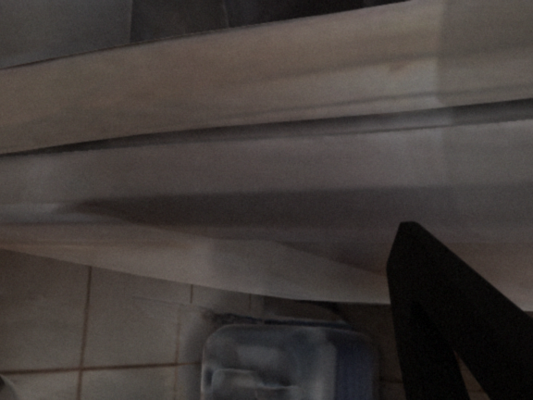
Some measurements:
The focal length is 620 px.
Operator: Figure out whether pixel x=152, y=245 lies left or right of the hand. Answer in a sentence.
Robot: In the photo, pixel x=152, y=245 is found to the left of the gripper.
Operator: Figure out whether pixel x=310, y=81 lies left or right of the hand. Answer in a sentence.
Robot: In the photo, pixel x=310, y=81 is found to the right of the gripper.
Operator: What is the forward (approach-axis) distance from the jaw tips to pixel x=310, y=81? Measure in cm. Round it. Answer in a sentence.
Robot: Pixel x=310, y=81 lies ahead of the gripper tips, along the gripper axis, by 11 cm.
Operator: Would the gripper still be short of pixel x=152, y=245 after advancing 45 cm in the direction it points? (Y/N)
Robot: N
